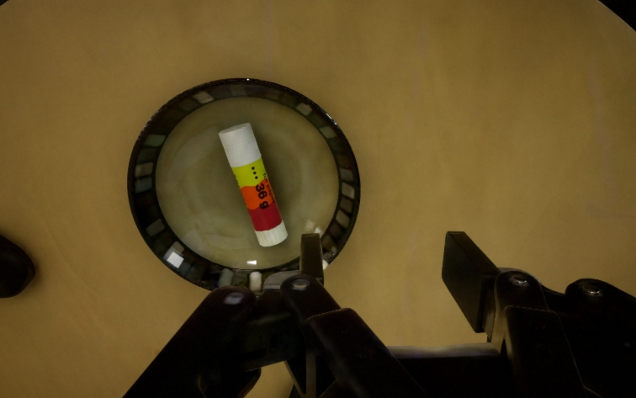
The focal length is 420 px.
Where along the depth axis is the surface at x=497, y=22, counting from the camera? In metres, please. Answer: 0.384 meters
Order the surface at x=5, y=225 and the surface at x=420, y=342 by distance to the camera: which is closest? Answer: the surface at x=5, y=225
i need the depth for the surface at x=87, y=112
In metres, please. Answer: 0.390 meters
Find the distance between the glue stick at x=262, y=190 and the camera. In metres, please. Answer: 0.383 meters
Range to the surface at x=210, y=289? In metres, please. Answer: 0.395 meters
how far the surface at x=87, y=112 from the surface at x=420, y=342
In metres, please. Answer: 0.433 meters
